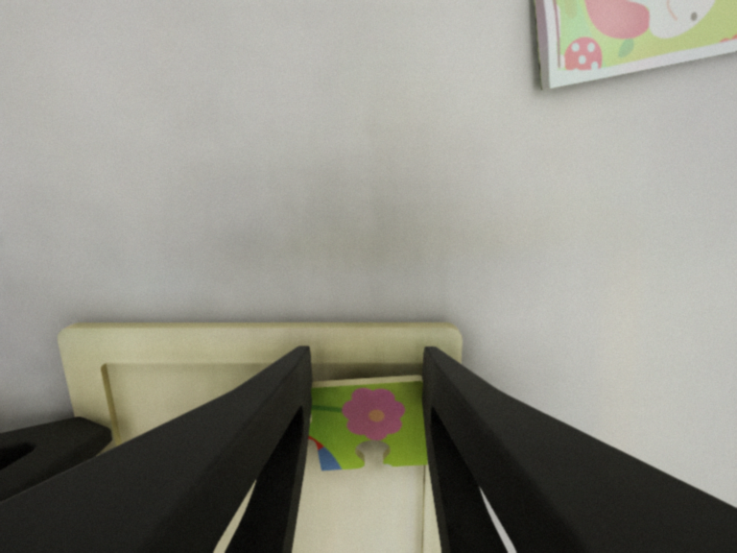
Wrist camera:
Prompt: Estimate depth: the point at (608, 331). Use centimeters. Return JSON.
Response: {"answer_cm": 11.4}

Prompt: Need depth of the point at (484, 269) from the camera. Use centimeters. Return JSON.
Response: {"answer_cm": 11.0}

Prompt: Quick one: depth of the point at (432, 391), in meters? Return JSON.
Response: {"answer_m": 0.086}

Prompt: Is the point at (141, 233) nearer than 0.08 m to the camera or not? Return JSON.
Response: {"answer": false}

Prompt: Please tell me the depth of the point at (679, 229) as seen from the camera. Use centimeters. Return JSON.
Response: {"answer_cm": 10.7}

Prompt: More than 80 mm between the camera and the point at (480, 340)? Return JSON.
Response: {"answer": true}

